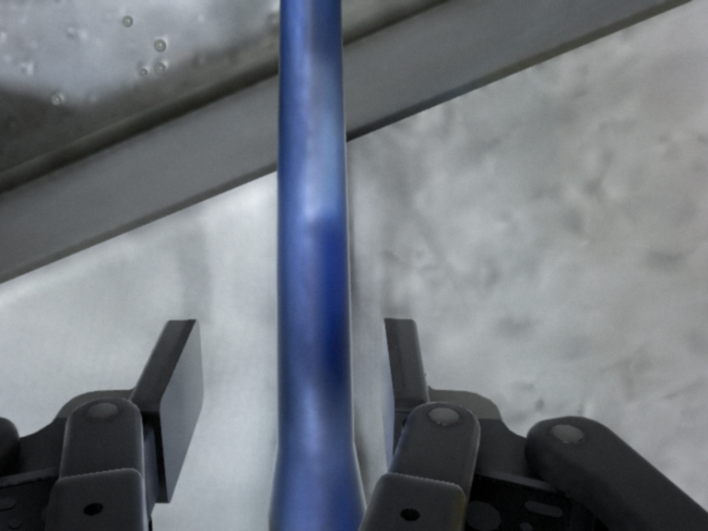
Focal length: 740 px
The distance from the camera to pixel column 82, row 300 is 17.9 centimeters.
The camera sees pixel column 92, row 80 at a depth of 43.9 centimeters.
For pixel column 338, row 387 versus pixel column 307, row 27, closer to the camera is pixel column 307, row 27.
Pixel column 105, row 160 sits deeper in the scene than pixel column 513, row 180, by 19.5 centimeters.
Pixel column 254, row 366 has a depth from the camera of 18.5 centimeters.
